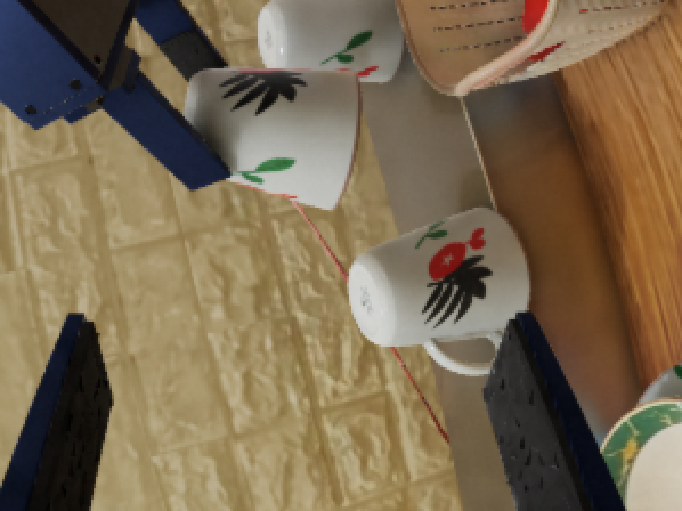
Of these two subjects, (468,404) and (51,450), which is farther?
(468,404)

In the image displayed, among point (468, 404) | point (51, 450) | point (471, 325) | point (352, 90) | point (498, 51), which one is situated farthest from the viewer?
point (468, 404)

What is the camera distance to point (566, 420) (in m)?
0.105

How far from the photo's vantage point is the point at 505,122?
39.5 cm

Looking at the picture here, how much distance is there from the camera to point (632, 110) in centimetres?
35.8

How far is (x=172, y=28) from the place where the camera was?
32.4 cm

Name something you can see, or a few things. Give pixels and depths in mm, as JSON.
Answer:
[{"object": "rooster mug", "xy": [322, 110], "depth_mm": 315}]

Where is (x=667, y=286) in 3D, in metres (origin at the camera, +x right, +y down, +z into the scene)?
(0.213, 0.019, 0.361)

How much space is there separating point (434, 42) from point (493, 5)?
0.062m

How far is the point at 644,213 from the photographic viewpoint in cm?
36.9

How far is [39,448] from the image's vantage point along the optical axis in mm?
90

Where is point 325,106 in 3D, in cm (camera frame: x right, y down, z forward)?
(-0.8, -7.8, 31.6)

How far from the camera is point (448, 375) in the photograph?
0.471 m

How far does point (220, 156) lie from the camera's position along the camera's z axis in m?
0.319

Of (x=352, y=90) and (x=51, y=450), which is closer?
(x=51, y=450)

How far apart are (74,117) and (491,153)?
0.836 feet

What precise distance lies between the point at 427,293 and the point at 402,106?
0.179m

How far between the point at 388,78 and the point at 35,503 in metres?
0.422
